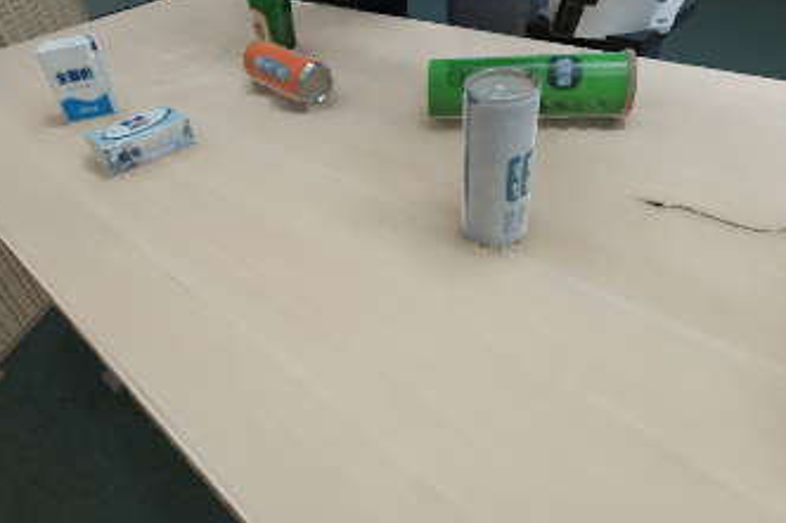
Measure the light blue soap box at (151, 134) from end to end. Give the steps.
Real size ~ 11.0 cm
Endpoints: (95, 156), (189, 121)
Size in pixels = sqrt((189 - 95)**2 + (156 - 121)**2) = 100 px
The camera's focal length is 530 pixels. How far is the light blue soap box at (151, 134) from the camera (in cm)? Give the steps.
Distance = focal length * real size / size in pixels = 530 * 11.0 / 100 = 58.3 cm
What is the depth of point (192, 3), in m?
1.180
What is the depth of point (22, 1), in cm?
139.3
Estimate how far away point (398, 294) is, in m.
0.399
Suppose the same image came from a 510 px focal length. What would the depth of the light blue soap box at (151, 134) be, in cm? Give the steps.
Distance = focal length * real size / size in pixels = 510 * 11.0 / 100 = 56.1 cm
